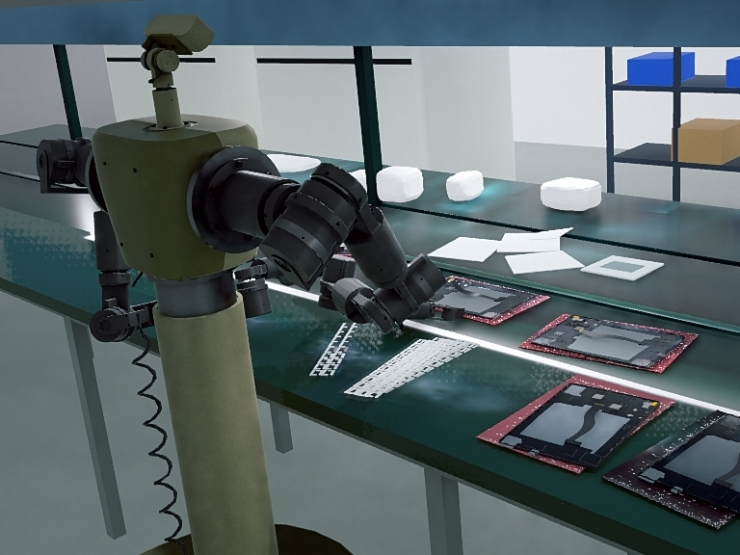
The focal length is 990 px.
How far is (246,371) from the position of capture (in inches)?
68.66

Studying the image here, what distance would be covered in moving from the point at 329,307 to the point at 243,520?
16.61 inches

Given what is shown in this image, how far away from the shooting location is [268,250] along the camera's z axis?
4.408 feet

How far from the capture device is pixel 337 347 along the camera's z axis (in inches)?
78.99

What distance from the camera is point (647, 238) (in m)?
2.511

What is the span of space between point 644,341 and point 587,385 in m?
0.240

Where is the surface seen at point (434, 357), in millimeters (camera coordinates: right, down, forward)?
(124, 155, 1914)

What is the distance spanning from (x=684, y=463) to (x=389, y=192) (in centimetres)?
174.2

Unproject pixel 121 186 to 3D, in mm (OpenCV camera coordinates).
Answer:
(-402, -148, 1609)

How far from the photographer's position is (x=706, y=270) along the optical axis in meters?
2.260

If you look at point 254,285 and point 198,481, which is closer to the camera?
point 198,481

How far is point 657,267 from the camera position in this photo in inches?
90.56

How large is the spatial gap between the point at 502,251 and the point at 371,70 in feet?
2.618

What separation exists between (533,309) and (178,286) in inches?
32.57

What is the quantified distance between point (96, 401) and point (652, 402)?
63.62 inches

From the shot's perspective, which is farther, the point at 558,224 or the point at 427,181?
the point at 427,181

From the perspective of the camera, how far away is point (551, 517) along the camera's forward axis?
1510 mm

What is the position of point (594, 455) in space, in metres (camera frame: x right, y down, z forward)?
(0.338, 0.268, 1.495)

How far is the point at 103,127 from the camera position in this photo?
1.692 meters

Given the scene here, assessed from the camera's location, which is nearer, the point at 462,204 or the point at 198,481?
the point at 198,481

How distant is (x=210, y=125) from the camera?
1602mm

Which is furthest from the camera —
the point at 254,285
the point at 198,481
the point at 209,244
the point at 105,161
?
the point at 254,285

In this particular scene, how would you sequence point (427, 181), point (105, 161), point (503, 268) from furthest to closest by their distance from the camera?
point (427, 181), point (503, 268), point (105, 161)
